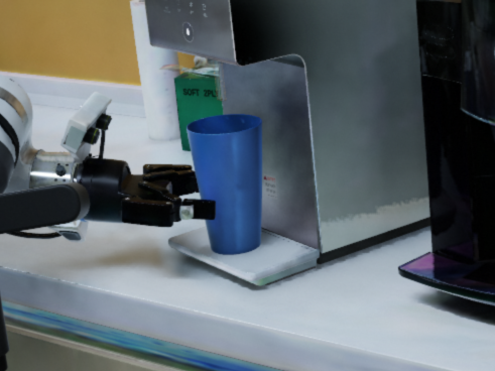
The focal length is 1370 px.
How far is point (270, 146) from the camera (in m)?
1.595
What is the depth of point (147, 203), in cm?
152.2
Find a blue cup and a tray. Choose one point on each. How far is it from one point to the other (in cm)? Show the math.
Blue cup: at (223, 150), depth ~ 152.7 cm
Tray: at (306, 259), depth ~ 156.2 cm
Difference in the image plane ~ 15.4 cm
Depth difference = 156.2 - 152.7 = 3.5 cm
Straight-line distance = sqrt(difference in the image plane**2 + depth difference**2) = sqrt(15.4**2 + 3.5**2) = 15.8 cm
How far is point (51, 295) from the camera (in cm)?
164.0
